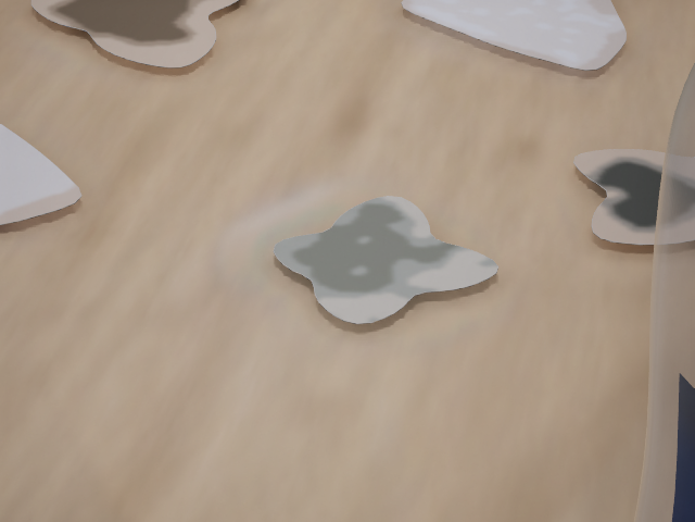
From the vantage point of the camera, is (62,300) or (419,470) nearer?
(419,470)

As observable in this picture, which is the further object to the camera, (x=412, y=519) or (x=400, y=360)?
(x=400, y=360)

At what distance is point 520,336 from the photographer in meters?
0.436

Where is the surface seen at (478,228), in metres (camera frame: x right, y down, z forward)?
(0.029, -0.007, 0.475)

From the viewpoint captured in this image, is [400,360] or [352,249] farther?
[352,249]

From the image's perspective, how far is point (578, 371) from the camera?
42.5 centimetres

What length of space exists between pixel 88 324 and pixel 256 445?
5.5cm

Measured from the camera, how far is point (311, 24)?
1.872ft

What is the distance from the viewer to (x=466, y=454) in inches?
15.71

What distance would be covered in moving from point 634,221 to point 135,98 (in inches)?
5.24

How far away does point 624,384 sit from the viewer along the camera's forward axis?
0.421 m

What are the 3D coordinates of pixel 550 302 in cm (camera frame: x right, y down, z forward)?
(4.3, 0.9, 44.8)

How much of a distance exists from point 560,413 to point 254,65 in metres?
0.170

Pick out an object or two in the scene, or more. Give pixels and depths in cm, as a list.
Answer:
- grey sticker [352, 264]: 45.4 cm

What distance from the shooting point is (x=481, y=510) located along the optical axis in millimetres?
384

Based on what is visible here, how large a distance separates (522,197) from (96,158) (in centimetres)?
10.1

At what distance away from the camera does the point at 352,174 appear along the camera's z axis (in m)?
0.496

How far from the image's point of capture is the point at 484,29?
564 mm
